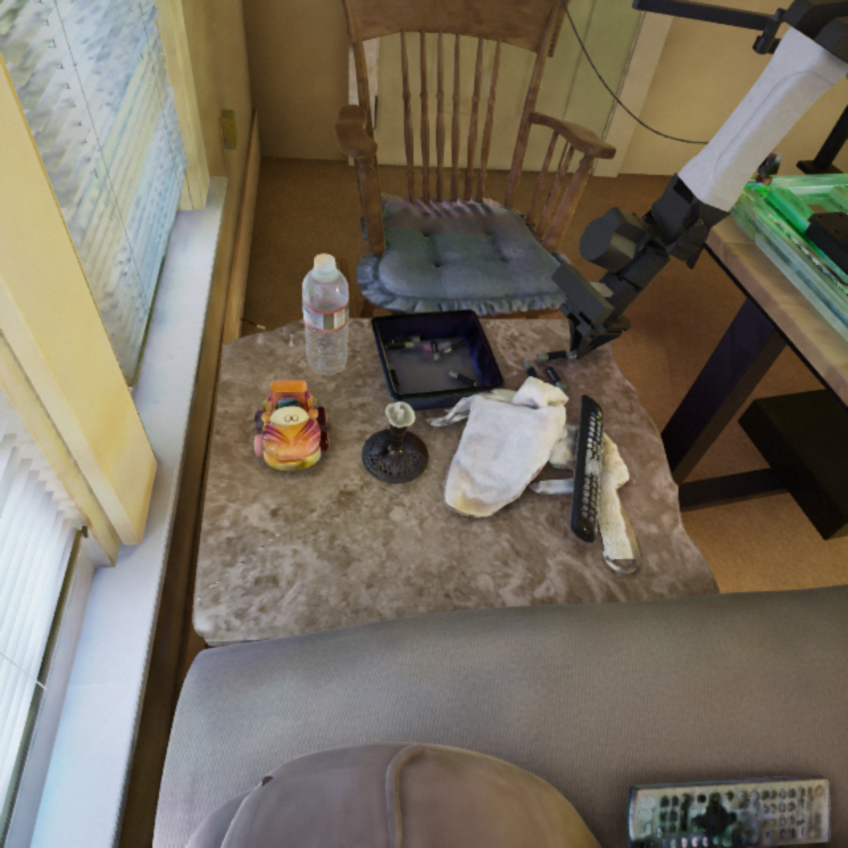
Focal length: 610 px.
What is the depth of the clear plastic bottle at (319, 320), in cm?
84.6
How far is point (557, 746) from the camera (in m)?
0.508
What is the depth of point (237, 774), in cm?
48.2
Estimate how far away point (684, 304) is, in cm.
209.4
